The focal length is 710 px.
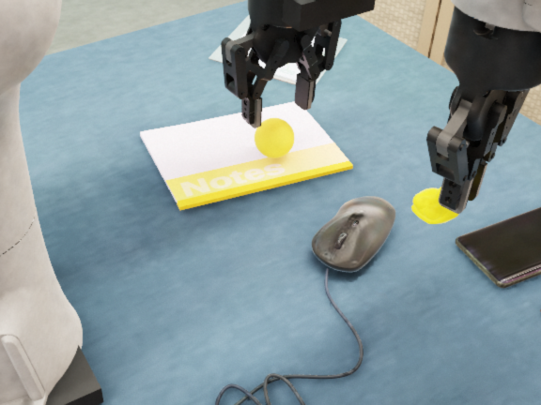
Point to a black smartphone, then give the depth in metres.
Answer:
(502, 246), 0.717 metres

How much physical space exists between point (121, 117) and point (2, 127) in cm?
46.5

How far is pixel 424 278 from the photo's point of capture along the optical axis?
0.69 m

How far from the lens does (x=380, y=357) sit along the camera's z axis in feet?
2.01

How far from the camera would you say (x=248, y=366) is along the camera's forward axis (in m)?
0.60

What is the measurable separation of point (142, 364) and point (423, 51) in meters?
1.16

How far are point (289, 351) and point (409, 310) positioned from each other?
12.2 cm

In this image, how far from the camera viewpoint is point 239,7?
3.708 feet

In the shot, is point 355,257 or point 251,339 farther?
point 355,257

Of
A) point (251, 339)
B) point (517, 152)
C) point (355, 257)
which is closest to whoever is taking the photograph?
point (251, 339)

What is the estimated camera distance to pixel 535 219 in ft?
2.46

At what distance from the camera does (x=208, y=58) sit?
3.282 feet

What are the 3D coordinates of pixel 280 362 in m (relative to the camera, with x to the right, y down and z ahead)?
(0.008, 0.136, 0.605)

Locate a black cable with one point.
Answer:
(346, 320)

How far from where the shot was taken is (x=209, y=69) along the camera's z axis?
977mm

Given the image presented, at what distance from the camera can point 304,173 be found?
0.80 metres

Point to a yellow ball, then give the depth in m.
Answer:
(268, 139), 0.788 m

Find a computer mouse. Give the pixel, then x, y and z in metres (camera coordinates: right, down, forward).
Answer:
(358, 239), at (0.084, 0.035, 0.682)

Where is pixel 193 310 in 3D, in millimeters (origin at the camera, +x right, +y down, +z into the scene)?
(-70, 98, 644)

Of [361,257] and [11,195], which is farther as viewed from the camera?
[361,257]

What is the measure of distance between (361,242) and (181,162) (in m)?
0.24
